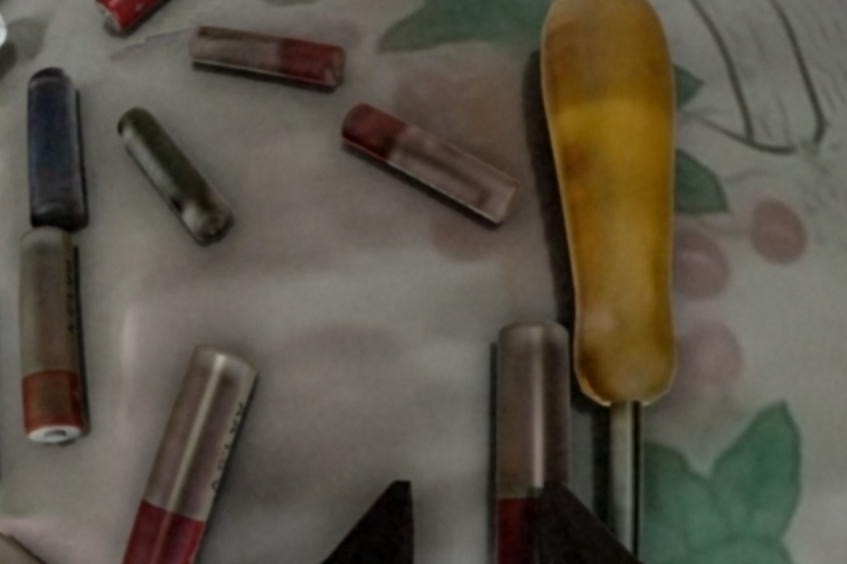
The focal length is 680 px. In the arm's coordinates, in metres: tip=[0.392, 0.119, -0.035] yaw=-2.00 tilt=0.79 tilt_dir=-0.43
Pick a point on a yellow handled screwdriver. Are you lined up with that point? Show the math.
Yellow handled screwdriver: at (634, 331)
Spot straight below the gripper: (475, 513)
Offset right in the image ≈ 0.028 m
Offset up in the image ≈ 0.032 m
Image right, in the arm's axes = (cos(yaw), sin(yaw)) = (cos(-2.00), sin(-2.00)) = (-0.416, -0.909)
Image up, in the arm's axes = (-sin(yaw), cos(yaw)) = (0.909, -0.416)
Move = offset right · image right + offset up · image up = 0.028 · (-0.416, -0.909) + 0.032 · (0.909, -0.416) = (0.017, -0.039) m
Goal = tip + move = (0.392, 0.119) + (0.017, -0.039) = (0.409, 0.080) m
Length of the move = √(0.017² + (-0.039)²) = 0.043 m
Lined up (within 0.02 m)? 0.043 ≥ 0.02, so no
